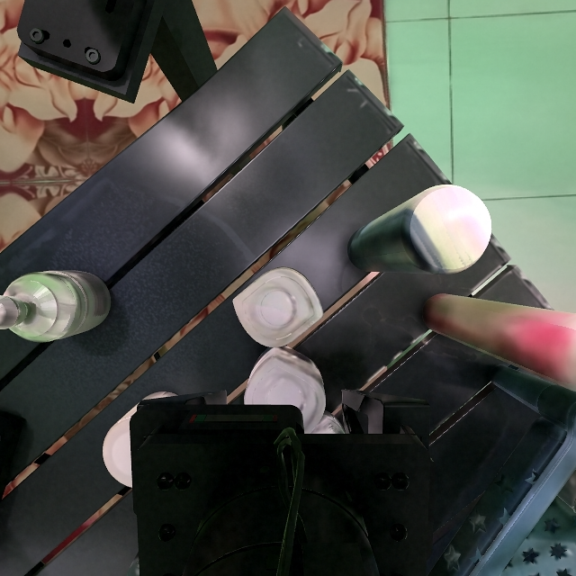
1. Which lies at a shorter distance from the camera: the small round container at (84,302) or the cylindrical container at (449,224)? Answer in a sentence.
Of the cylindrical container at (449,224) and the small round container at (84,302), the one nearer the lens is the cylindrical container.
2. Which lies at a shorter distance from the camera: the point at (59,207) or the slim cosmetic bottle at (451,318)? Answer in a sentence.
Of the slim cosmetic bottle at (451,318) and the point at (59,207), the one nearer the lens is the slim cosmetic bottle at (451,318).
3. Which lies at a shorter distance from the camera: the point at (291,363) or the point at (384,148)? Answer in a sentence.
Of the point at (384,148) and the point at (291,363), the one nearer the lens is the point at (291,363).
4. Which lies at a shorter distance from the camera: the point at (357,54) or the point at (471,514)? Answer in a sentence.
Of the point at (471,514) and the point at (357,54), the one nearer the lens is the point at (471,514).
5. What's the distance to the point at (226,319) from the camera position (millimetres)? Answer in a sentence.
The point at (226,319) sits 234mm from the camera.
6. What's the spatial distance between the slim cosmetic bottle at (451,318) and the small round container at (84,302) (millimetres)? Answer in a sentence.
The small round container at (84,302) lies at a distance from the slim cosmetic bottle at (451,318) of about 236mm.
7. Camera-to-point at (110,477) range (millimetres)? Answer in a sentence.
The distance from the camera to the point at (110,477) is 243mm.
